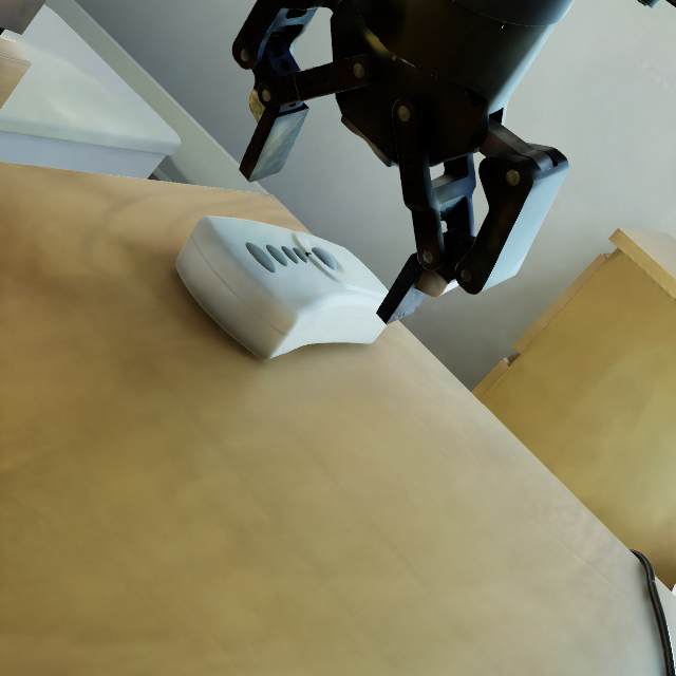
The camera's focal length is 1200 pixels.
camera depth of the white controller located at [246, 286] (cm): 48
camera proximity the wooden drawer located at [531, 332] vs the black cord located at [668, 641]: black cord
camera proximity the spot at [101, 76] vs the spot at [509, 214]: spot at [509, 214]
the spot at [337, 68] distance from lens (cm): 47
distance camera to the spot at [6, 160] (cm): 179
